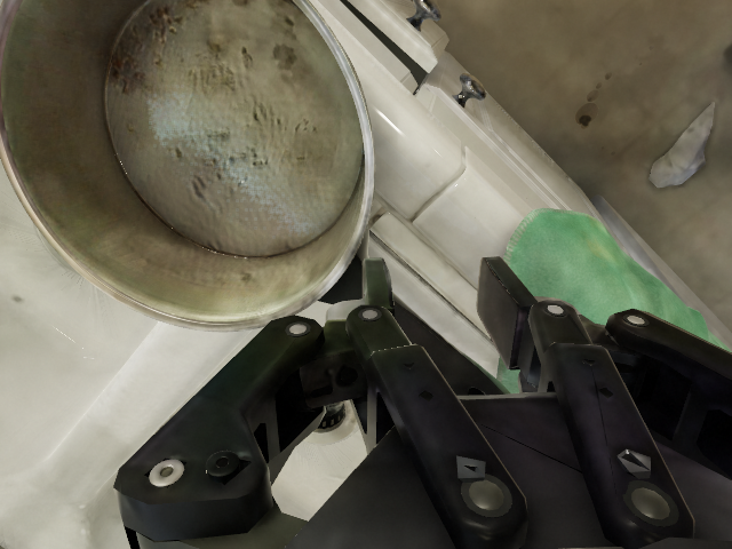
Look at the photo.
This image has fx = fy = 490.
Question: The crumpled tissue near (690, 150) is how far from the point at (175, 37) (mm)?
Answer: 1124mm

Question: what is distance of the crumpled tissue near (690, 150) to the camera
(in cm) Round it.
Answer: 103cm

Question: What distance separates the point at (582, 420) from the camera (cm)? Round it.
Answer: 9cm

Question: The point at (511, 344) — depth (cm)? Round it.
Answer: 14cm

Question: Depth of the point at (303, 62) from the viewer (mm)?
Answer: 223mm

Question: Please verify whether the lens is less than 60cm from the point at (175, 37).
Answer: yes

